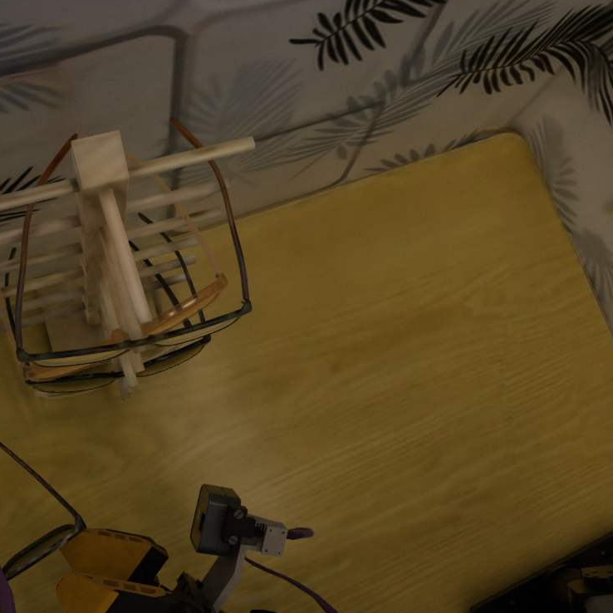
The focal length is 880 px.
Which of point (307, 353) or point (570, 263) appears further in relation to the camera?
point (570, 263)

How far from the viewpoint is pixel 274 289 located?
87.4 cm

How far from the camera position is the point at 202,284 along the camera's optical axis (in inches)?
33.81

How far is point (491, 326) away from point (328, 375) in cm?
18.5

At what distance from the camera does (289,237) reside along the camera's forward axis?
886 millimetres

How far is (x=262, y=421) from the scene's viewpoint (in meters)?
0.852

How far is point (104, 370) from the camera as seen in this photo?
0.825 meters

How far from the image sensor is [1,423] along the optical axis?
0.798m

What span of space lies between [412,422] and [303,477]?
0.408 ft

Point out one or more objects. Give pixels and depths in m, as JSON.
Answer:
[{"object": "dark frame clear eyeglasses", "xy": [87, 358], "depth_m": 0.510}, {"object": "translucent orange glasses", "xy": [176, 311], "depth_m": 0.569}, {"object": "wooden display rack", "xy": [71, 301], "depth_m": 0.817}]

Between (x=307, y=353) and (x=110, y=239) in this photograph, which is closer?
(x=110, y=239)

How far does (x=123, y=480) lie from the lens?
814mm

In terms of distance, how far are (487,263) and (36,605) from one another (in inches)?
21.75

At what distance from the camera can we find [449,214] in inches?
36.63

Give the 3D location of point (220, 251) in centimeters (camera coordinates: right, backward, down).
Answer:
(-8.5, -86.8, -5.5)

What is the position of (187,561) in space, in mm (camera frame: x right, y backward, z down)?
(-110, -816, 236)

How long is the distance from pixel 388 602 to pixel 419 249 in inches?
13.95

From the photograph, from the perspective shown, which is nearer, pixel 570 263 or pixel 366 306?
pixel 366 306
